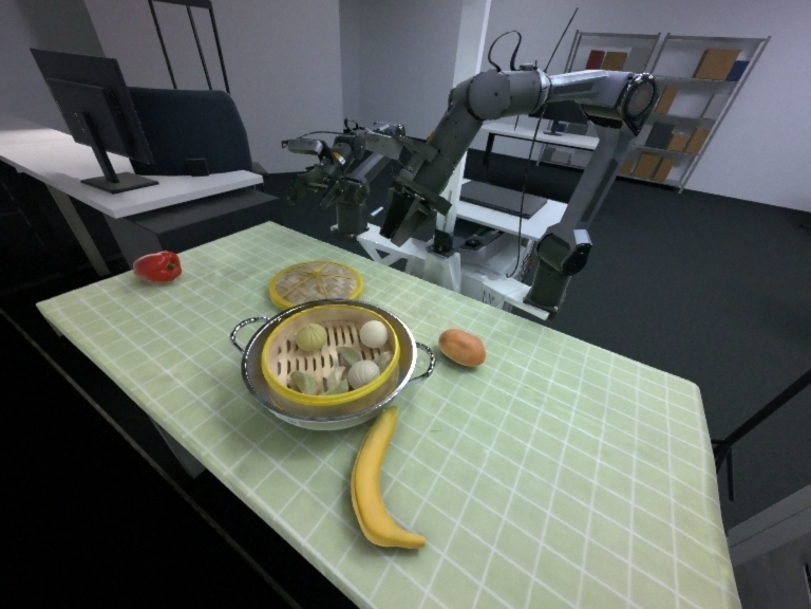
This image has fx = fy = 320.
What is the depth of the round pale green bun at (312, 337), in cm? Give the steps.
Actual size ≈ 5.2 cm
Edges: (295, 337), (327, 337)
Size in the image = 327 - 295 = 32 px
Distance = focal length · actual size / size in the image = 320 · 5.2 / 32 = 52.0 cm
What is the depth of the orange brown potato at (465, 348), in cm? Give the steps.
Actual size ≈ 9.1 cm
Edges: (439, 338), (485, 356)
Size in the image = √((485 - 439)² + (356 - 338)²) = 49 px
Distance = focal length · actual size / size in the image = 320 · 9.1 / 49 = 59.4 cm
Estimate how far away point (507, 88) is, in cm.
43.3
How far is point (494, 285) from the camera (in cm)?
91.1
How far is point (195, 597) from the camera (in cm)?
85.4
